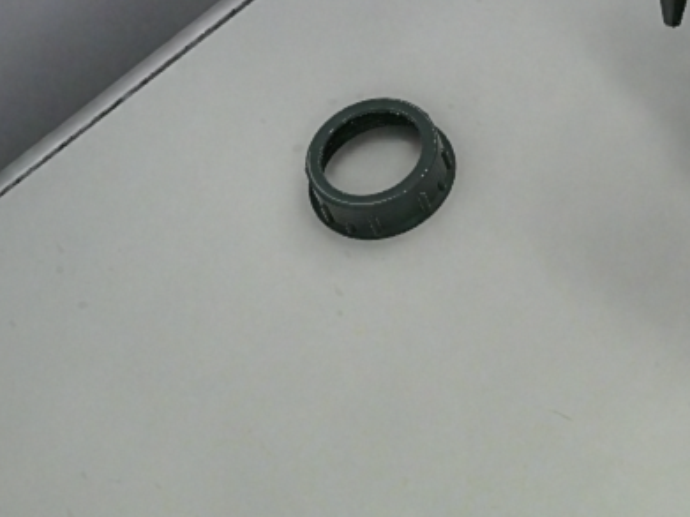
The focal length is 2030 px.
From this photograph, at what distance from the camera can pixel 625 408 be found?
822 millimetres

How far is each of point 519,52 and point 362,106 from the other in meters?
0.081

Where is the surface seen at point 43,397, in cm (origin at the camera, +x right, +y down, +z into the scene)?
(-13.4, 6.2, 90.9)

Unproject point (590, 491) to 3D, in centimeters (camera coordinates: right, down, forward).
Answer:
(9.8, 9.3, 80.6)

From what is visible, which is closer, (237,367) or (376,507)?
(376,507)

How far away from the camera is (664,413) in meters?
0.816

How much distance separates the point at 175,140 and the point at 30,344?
0.123 meters

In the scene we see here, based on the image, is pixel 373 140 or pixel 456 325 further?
pixel 373 140

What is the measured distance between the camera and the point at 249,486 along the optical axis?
2.797 feet

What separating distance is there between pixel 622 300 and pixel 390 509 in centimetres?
13.2

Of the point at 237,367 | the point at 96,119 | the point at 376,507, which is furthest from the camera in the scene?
the point at 96,119

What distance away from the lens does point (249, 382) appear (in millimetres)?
882

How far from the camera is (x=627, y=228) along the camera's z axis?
34.30 inches

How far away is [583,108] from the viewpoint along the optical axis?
915 millimetres

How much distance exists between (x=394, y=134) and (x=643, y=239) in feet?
0.446

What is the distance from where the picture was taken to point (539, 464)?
819 mm

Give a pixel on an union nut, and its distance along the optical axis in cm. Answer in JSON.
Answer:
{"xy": [378, 223], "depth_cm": 90.0}

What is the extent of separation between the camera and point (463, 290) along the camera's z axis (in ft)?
2.879
